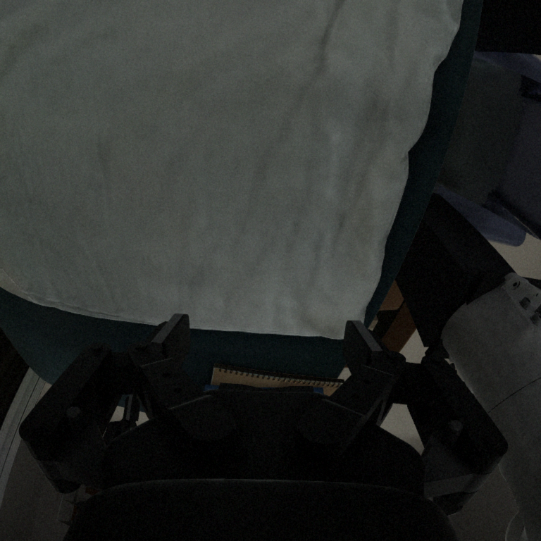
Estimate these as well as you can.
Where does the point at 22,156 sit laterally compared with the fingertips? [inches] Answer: 10 in to the left.
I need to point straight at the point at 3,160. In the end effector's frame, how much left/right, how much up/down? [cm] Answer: 30 cm to the left, then 15 cm up.
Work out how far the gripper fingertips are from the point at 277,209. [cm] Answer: Approximately 13 cm.
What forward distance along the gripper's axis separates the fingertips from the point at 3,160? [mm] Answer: Approximately 80 mm.
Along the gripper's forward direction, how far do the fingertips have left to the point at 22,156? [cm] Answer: Approximately 8 cm.
